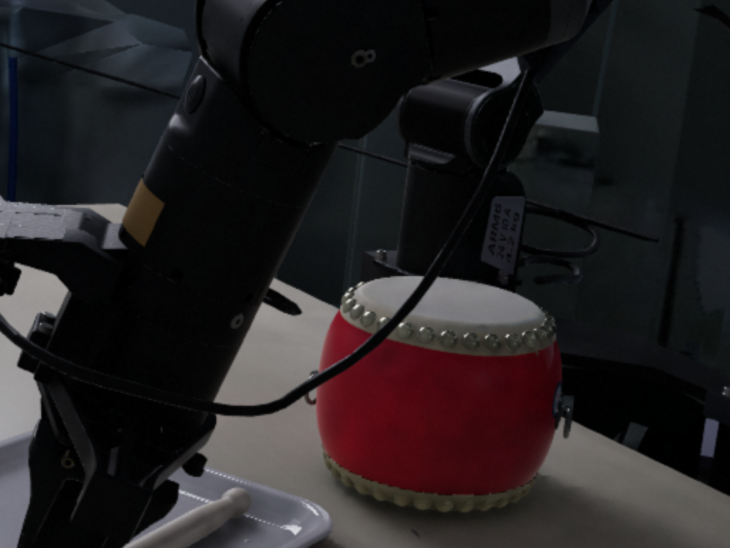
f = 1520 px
> I want the one farther from the camera, the point at [312, 27] or the red drum @ [477, 362].
A) the red drum @ [477, 362]
B) the point at [312, 27]
A
> Estimate the camera's range to the point at [117, 218].
A) 298 cm
B) 146 cm
B
> Say how far the point at [197, 209] is from the red drum @ [477, 362].
A) 17 cm
B) 31 cm
B
> Which is closer to the camera if you compare the point at [2, 404] and the point at [197, 209]?
A) the point at [2, 404]
B) the point at [197, 209]
B
> I'd like the distance from the camera to the point at [255, 320].
A) 116 cm
B) 74 cm
C) 30 cm
D) 47 cm
A
> The point at [40, 356] — depth?
A) 47 cm
B) 22 cm
C) 103 cm
D) 10 cm
A
> How far is the point at [527, 544] from where the picture was taken?
A) 171 cm
B) 80 cm
B
> The point at [255, 320] from the point at [527, 544], distance?
A) 41 cm
B) 70 cm
A
